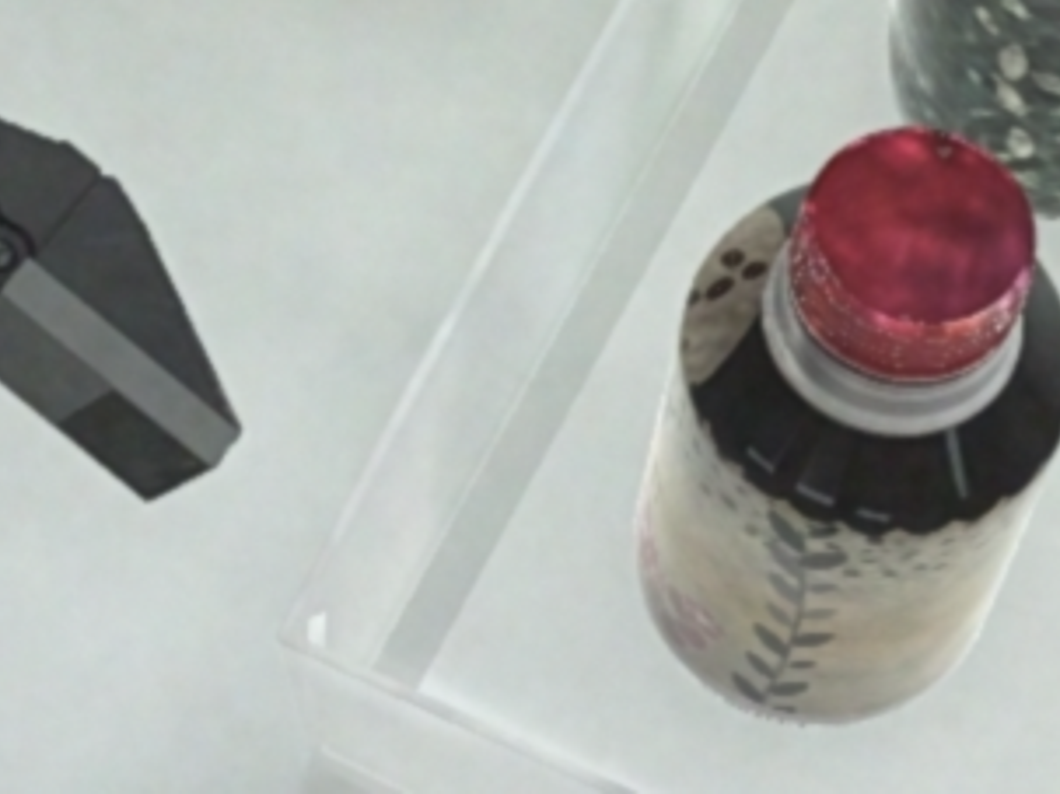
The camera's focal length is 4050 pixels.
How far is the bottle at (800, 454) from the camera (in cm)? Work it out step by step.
Actual size: about 6.2 cm
Edge pixels: (661, 410), (1024, 527)
Size in the image = sqrt((1024 - 661)^2 + (527 - 410)^2) = 381 px
Depth = focal length * actual size / size in the image = 4050 * 6.2 / 381 = 65.9 cm
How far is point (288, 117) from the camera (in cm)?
77.3
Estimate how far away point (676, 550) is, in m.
0.683
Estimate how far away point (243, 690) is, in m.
0.711
